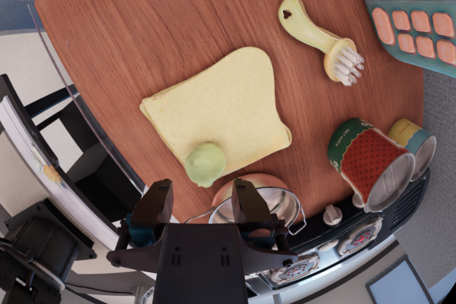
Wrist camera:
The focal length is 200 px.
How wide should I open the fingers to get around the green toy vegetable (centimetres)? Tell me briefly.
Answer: My estimate is 3.1 cm.
